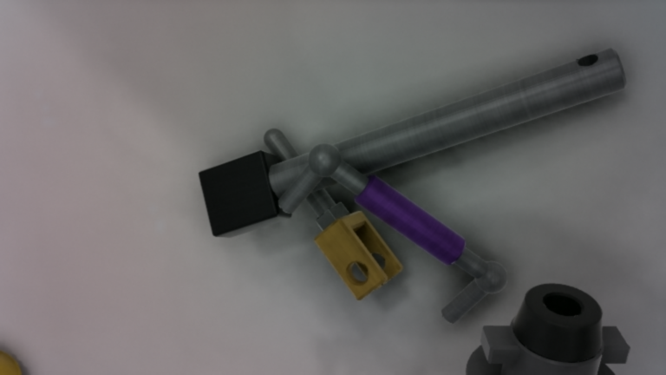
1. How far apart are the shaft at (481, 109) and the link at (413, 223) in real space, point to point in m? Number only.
0.038
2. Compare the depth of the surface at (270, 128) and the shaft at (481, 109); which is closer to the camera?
shaft at (481, 109)
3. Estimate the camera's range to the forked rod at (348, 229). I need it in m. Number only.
0.217
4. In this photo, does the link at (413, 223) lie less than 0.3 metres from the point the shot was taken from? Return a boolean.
true
